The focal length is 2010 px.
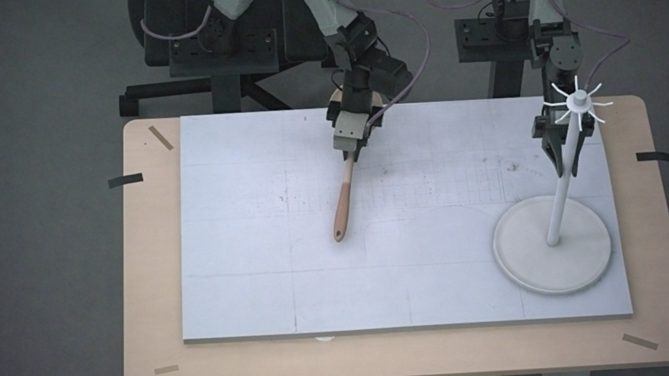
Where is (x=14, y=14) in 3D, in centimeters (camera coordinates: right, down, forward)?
(-78.3, -42.4, 490.7)

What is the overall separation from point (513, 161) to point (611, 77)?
112.7 cm

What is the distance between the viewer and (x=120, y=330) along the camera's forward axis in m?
4.320

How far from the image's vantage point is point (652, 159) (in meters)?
3.764

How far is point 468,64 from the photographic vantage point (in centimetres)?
481.6

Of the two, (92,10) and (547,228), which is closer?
(547,228)

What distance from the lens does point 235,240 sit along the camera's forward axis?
3626mm

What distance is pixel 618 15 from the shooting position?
193.71 inches

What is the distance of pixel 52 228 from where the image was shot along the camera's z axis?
176.93 inches

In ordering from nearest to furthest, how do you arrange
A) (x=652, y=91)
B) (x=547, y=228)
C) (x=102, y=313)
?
(x=547, y=228) < (x=102, y=313) < (x=652, y=91)

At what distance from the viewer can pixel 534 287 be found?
11.643ft

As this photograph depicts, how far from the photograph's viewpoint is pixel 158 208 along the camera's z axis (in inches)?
145.44

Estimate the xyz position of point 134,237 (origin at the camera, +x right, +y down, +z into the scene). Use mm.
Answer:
(-364, 91, 3654)

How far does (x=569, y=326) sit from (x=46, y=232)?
1.429 m

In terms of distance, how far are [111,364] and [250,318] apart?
2.699ft

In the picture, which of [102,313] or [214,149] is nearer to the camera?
[214,149]

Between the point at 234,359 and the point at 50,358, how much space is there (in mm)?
892
